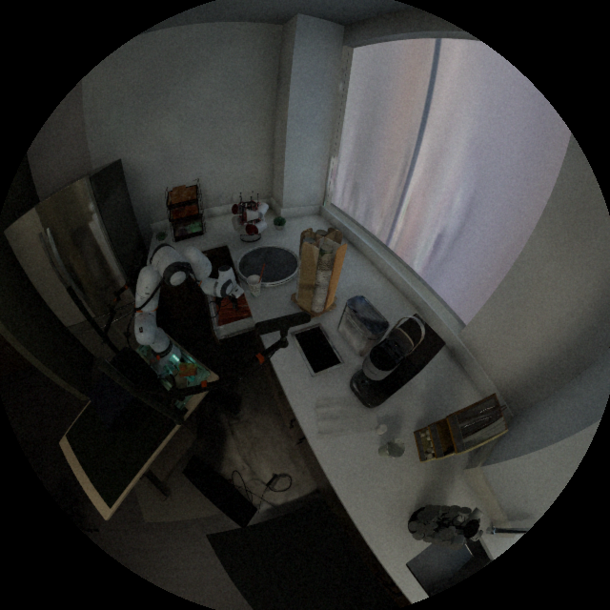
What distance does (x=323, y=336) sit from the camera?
1213 mm

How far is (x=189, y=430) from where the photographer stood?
1.298m

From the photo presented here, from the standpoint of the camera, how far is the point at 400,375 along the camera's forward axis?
82.0cm

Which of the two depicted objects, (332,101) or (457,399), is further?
(332,101)

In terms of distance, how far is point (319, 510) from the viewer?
1116 millimetres

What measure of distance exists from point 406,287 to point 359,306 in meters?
0.595

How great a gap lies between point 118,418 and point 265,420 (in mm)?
1164

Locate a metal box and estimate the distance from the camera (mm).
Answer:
[366, 317], 1015 mm

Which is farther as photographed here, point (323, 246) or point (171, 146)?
point (171, 146)

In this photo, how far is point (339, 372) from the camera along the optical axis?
105.0 centimetres

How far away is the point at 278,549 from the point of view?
85.7 centimetres

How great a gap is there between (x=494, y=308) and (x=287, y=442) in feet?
5.560

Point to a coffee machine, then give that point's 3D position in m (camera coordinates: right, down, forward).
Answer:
(414, 338), at (0.450, 0.139, 0.819)

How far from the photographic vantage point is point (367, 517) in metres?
0.573

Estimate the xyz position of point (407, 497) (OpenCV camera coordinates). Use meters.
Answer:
(0.451, 0.845, 0.623)

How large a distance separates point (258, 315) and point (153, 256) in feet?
2.207

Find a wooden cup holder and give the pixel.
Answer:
(338, 259)

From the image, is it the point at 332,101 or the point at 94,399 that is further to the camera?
the point at 332,101

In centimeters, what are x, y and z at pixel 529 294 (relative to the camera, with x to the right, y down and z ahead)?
(106.5, -5.2, 64.5)

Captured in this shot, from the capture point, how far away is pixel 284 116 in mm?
1398
